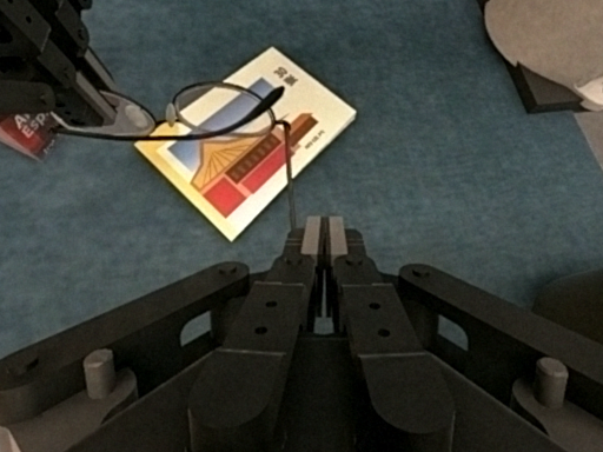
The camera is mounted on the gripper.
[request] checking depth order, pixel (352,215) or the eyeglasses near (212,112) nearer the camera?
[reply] The eyeglasses near (212,112)
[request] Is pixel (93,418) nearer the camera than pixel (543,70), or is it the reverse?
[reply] Pixel (93,418)
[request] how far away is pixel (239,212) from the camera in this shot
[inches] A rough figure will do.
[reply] 12 inches
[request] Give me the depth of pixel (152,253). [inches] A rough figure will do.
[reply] 12 inches
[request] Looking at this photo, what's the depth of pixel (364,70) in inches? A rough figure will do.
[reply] 14 inches
